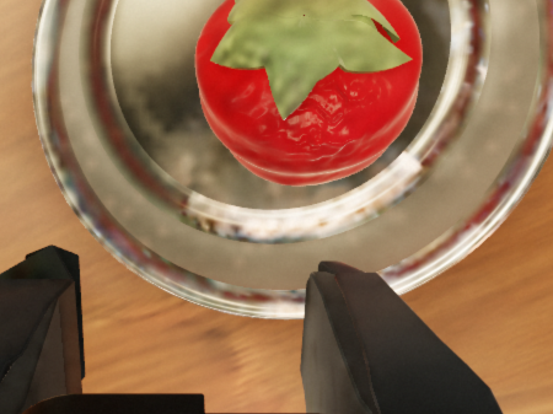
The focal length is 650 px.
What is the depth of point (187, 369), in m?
0.176
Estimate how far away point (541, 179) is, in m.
0.155
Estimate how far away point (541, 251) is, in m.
0.163
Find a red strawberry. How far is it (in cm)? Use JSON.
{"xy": [274, 44], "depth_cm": 10.4}
